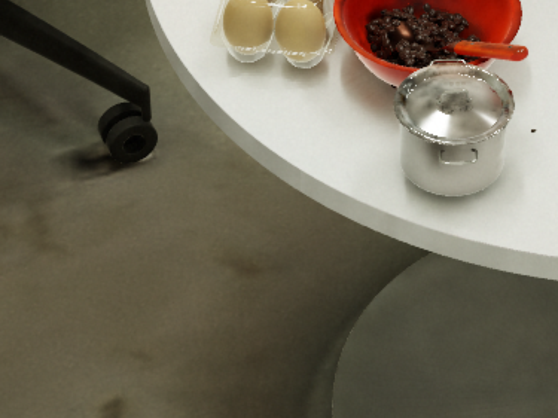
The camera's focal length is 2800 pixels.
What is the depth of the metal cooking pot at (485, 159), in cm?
232.0
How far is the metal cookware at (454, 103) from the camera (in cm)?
231.0
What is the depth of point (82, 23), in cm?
357.5
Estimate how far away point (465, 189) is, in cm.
233.1
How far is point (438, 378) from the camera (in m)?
3.130
